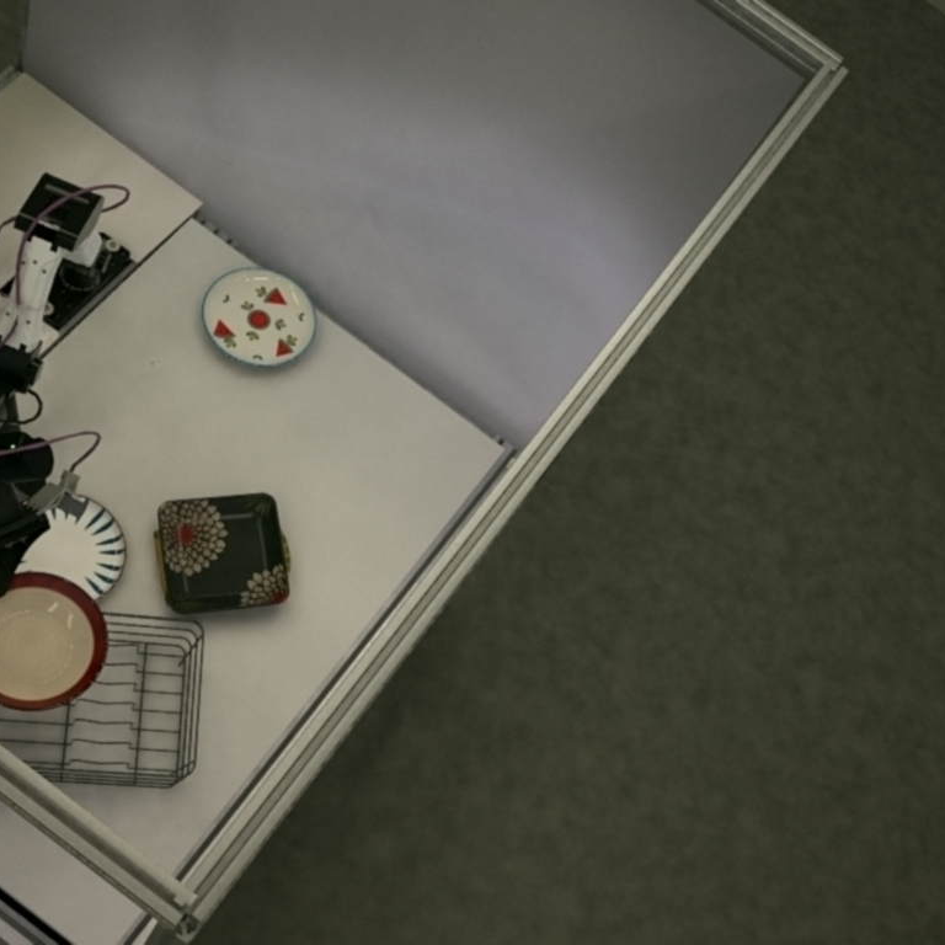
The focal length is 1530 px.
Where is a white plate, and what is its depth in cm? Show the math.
Position in the image: (252, 332)
Endpoints: (201, 317), (316, 317)
Size in pixels = 316 − 201 = 115 px
Actual size ≈ 20.2 cm
Distance from the camera = focal length × actual size / size in pixels = 1530 × 20.2 / 115 = 268.7 cm
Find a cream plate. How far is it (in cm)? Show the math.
Position in the image: (22, 656)
Endpoints: (31, 570), (31, 710)
Size in pixels = 710 − 570 = 140 px
Actual size ≈ 20.1 cm
Distance from the camera = focal length × actual size / size in pixels = 1530 × 20.1 / 140 = 219.7 cm
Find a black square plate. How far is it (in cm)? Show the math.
Position in the image: (243, 551)
Endpoints: (162, 559), (282, 546)
Size in pixels = √((282 − 162)² + (559 − 546)²) = 121 px
Actual size ≈ 19.3 cm
Distance from the camera = focal length × actual size / size in pixels = 1530 × 19.3 / 121 = 244.0 cm
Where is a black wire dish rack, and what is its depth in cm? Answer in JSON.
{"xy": [181, 777], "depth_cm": 222.1}
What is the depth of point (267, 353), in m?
2.67
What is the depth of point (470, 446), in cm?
273.9
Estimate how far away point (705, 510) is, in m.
3.75
